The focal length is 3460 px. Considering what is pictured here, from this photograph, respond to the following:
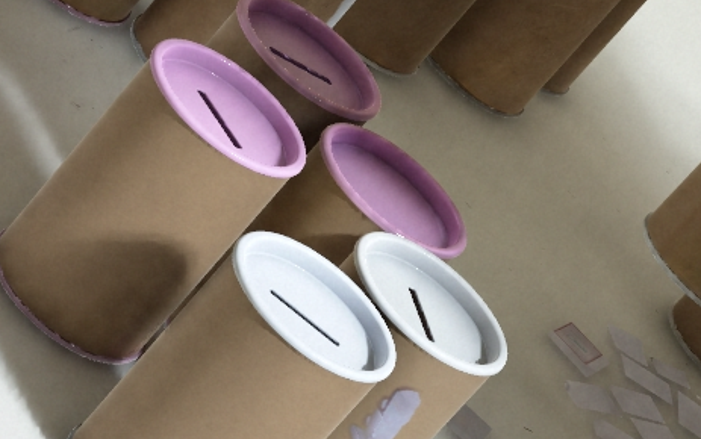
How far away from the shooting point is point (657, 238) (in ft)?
5.096

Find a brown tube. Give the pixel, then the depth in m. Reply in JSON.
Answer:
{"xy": [141, 264], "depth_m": 1.307}

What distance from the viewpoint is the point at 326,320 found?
125.2cm

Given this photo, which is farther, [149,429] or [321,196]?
[321,196]

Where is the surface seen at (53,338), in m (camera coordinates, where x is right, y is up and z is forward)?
(-0.113, -0.045, 1.322)

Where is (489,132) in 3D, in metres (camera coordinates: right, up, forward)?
(0.072, 0.045, 1.775)

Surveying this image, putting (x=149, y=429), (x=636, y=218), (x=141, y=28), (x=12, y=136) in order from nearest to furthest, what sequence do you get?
(x=149, y=429) → (x=12, y=136) → (x=141, y=28) → (x=636, y=218)

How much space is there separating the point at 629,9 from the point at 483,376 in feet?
1.938

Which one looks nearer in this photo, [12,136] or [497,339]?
[497,339]

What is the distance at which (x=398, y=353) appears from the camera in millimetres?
1272

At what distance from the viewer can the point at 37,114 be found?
1456mm

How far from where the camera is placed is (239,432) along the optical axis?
122.5cm

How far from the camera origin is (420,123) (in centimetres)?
172.3

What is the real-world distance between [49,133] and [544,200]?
380 millimetres

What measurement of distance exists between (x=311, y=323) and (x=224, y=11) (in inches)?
11.56

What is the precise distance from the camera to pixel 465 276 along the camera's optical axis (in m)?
1.621

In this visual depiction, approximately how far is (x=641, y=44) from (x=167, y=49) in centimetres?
76.1

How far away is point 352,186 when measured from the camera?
133.3 cm
